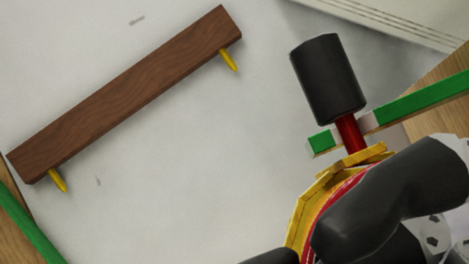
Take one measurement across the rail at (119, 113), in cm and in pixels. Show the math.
Actual span: about 19.9 cm
Edge pixels: (23, 181), (239, 29)
Apparent span = sqrt((239 - 23)^2 + (181 - 29)^2) = 264 px
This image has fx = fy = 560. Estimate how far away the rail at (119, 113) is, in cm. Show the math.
Distance from the camera = focal length * actual span / apparent span = 560 * 19.9 / 264 = 42.2 cm
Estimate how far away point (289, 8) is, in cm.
44.3
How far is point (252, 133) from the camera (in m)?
0.441
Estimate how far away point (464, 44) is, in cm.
21.6
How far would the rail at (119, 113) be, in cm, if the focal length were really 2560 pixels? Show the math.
Distance from the camera = focal length * actual span / apparent span = 2560 * 19.9 / 264 = 193.0 cm
